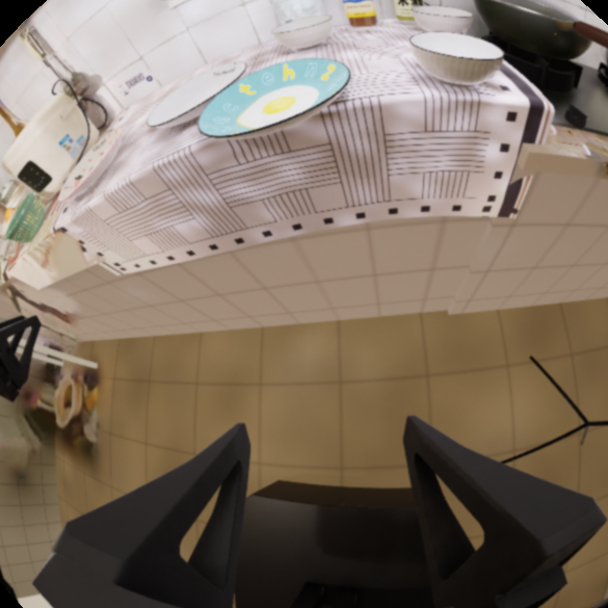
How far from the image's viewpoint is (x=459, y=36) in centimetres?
21.8

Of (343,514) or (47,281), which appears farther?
(47,281)

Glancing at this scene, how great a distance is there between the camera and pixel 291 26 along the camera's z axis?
0.38 meters

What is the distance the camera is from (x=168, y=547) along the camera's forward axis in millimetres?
38

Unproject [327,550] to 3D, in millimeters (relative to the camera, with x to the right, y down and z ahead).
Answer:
(56, 642, 543)

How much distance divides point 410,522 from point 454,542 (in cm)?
68.7

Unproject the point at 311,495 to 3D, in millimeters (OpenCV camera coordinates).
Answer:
(17, 545, 684)

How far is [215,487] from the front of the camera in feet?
0.21

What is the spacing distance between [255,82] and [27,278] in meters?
0.89

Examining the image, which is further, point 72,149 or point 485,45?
point 72,149

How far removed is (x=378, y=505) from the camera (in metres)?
0.58

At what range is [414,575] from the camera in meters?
0.45

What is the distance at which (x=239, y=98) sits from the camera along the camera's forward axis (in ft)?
1.07

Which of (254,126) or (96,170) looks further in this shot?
(96,170)

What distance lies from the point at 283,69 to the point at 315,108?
17.5cm

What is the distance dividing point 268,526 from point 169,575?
80.0 centimetres

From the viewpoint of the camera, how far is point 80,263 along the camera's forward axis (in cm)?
56.4
